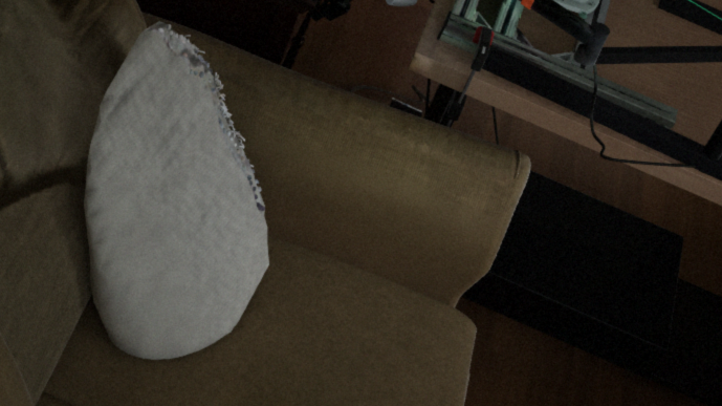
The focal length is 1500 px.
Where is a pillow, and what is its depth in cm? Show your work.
Location: (174, 259)
Edges: (158, 20), (187, 354)
Size in pixels = √((187 - 158)² + (354 - 20)²) = 335 px
Real size ≈ 48.5 cm
Depth = focal length · real size / size in pixels = 1500 · 48.5 / 335 = 217.2 cm
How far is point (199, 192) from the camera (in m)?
2.09
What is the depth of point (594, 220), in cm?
310.6
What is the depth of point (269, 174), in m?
2.29
